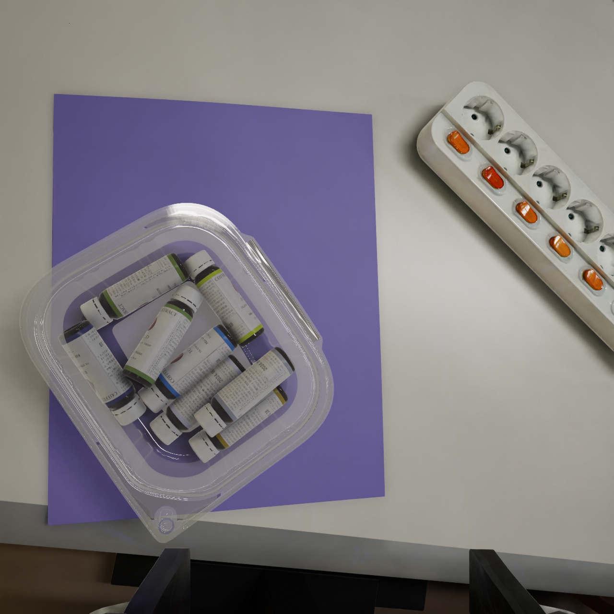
What's the forward offset of the white power strip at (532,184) from the fingertips along the tool axis?
Roughly 28.2 cm

Is the clear plastic container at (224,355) located at the right of the gripper, in this picture?
No

The white power strip — left of the gripper or not?
No

Work out how far left or right the surface at (277,140) is from the claw.
Left 3.2 cm

